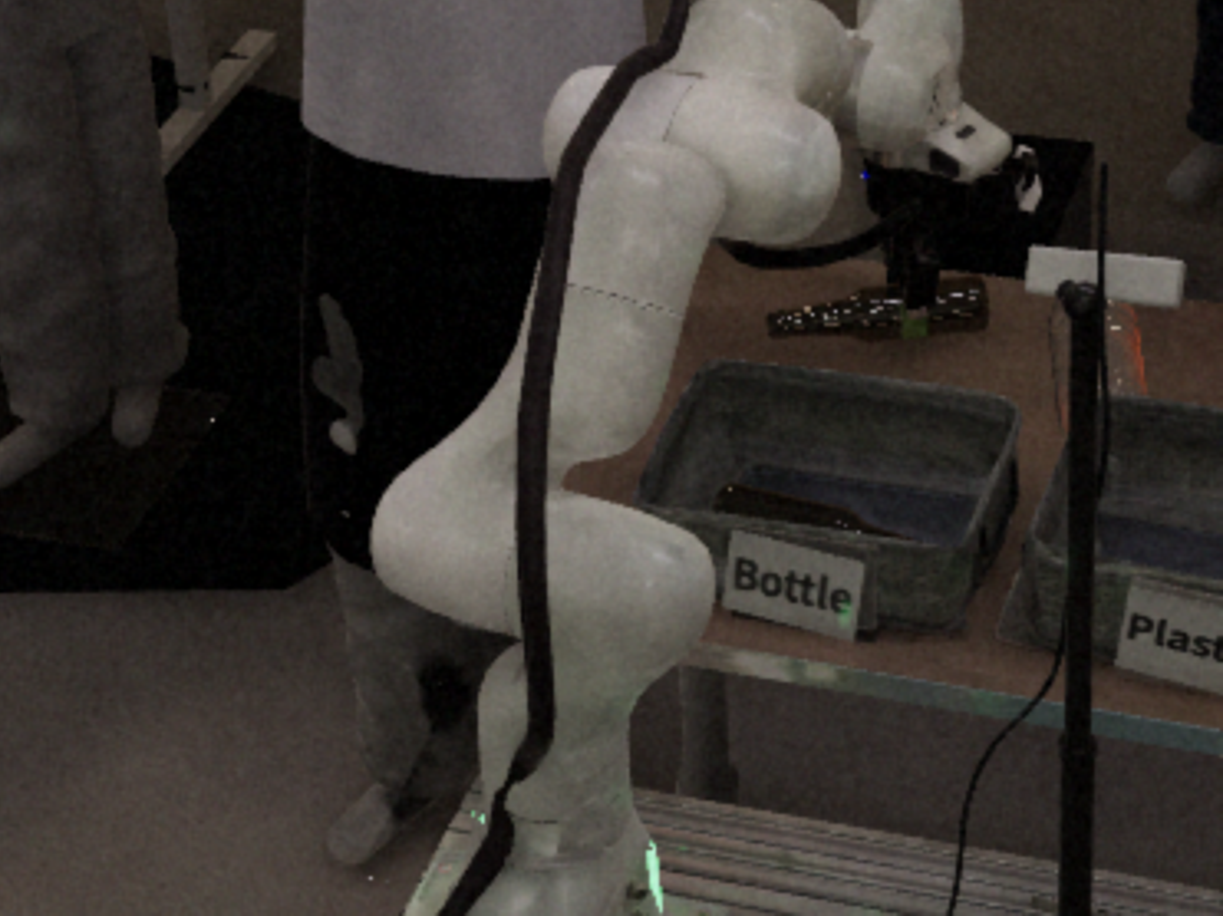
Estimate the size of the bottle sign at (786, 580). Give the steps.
True size ~ 12.4 cm
Endpoints: (725, 570), (876, 596)
Size in the image = sqrt((876 - 725)**2 + (596 - 570)**2) = 153 px
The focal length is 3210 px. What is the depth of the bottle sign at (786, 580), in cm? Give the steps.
Distance = focal length * true size / size in the image = 3210 * 12.4 / 153 = 260.2 cm
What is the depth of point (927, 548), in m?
2.494
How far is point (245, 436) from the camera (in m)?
4.441
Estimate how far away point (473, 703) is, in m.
3.615
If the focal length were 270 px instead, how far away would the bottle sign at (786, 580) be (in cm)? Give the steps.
Distance = focal length * true size / size in the image = 270 * 12.4 / 153 = 21.9 cm
